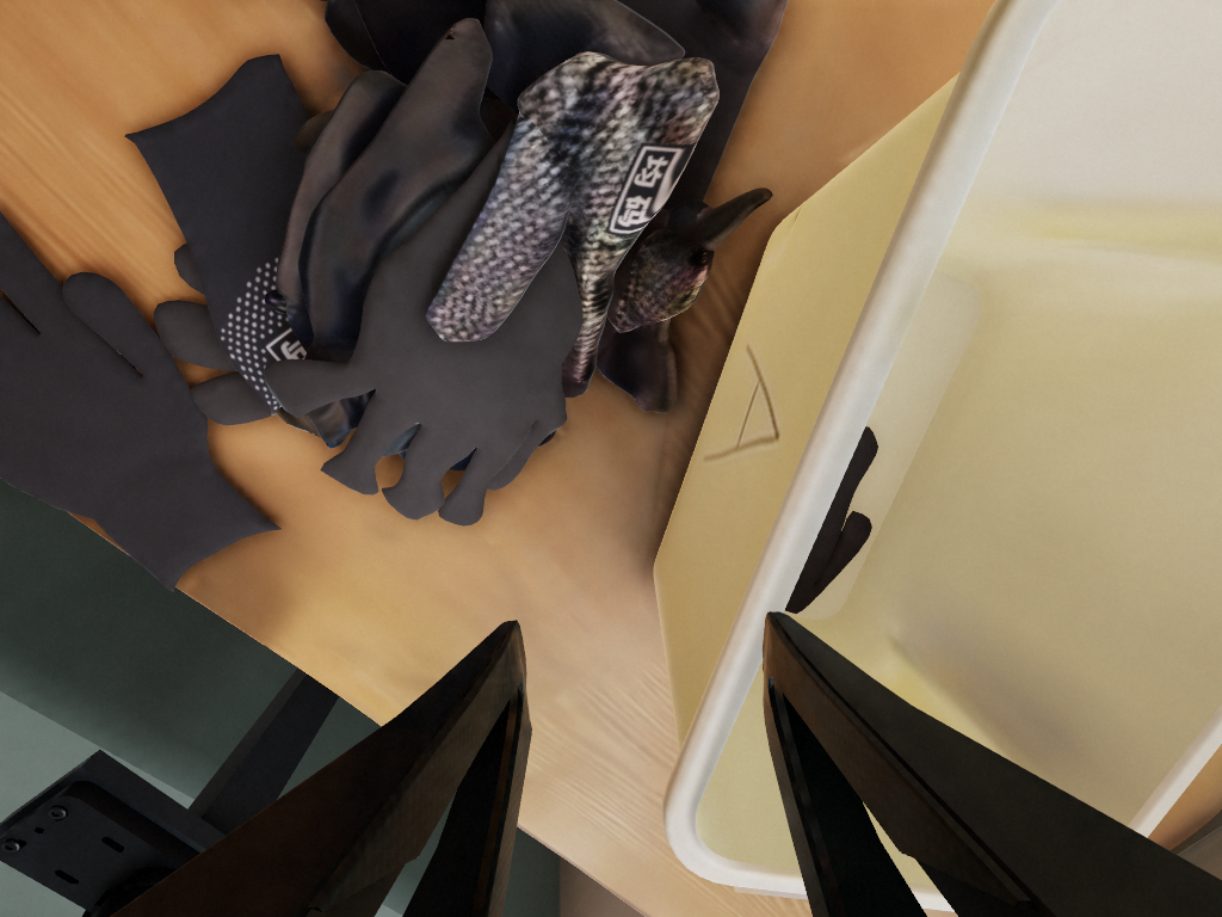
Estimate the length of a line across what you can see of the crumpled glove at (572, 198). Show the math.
Physical span ~ 5.5 cm
Endpoints: (500, 166), (641, 230)
Apparent span = sqrt((641 - 500)**2 + (230 - 166)**2) = 155 px
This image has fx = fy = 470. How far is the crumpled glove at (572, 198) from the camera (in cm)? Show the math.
Distance = focal length * physical span / apparent span = 470 * 5.5 / 155 = 16.7 cm
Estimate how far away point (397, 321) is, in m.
0.174
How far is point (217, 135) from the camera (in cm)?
20.1
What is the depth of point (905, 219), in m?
0.107
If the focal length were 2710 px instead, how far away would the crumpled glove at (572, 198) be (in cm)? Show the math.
Distance = focal length * physical span / apparent span = 2710 * 5.5 / 155 = 96.2 cm
